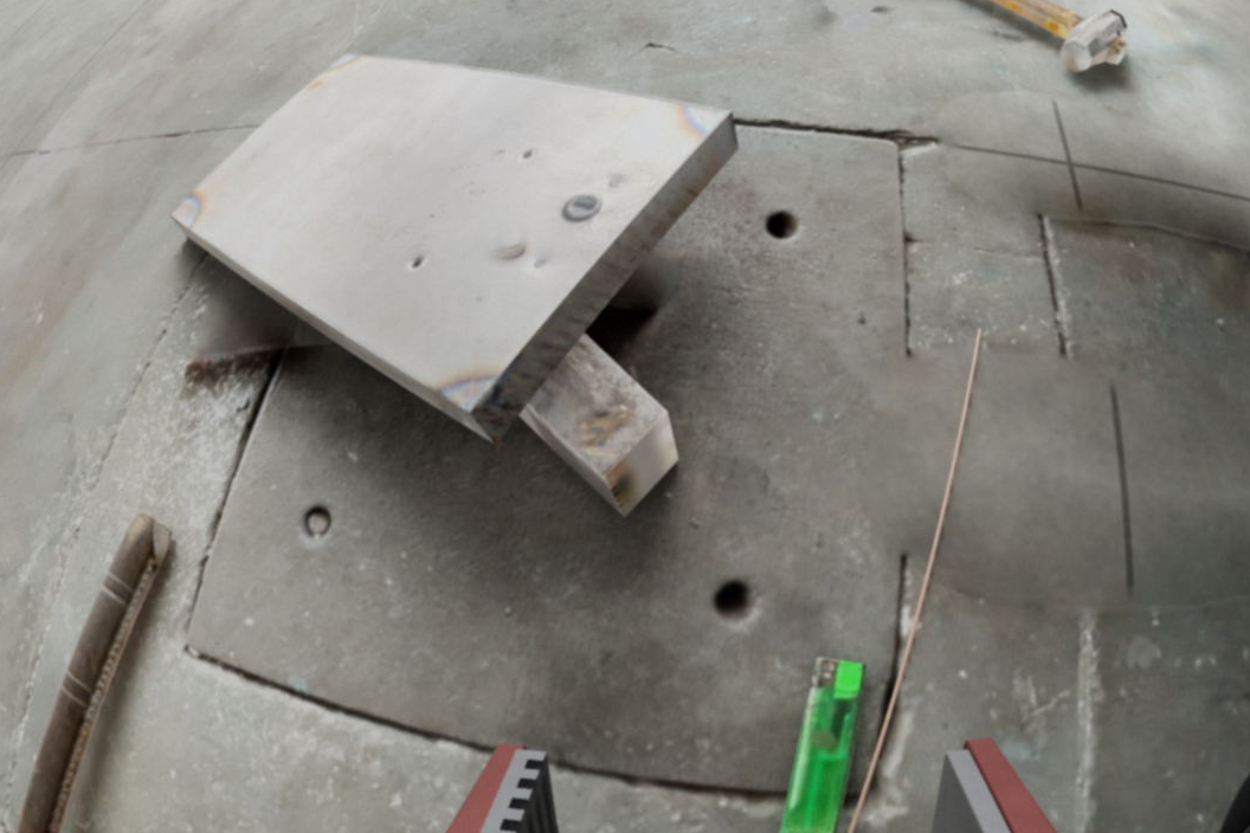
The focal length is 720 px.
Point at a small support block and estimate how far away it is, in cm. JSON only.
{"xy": [593, 398], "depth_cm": 30.3}
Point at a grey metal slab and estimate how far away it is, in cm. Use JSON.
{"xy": [400, 253], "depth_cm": 33.5}
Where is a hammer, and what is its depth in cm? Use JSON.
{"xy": [1103, 36], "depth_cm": 48.0}
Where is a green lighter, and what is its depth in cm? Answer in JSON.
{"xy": [816, 802], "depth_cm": 24.7}
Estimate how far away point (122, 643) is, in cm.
27.2
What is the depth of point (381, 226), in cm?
35.3
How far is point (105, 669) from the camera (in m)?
0.26
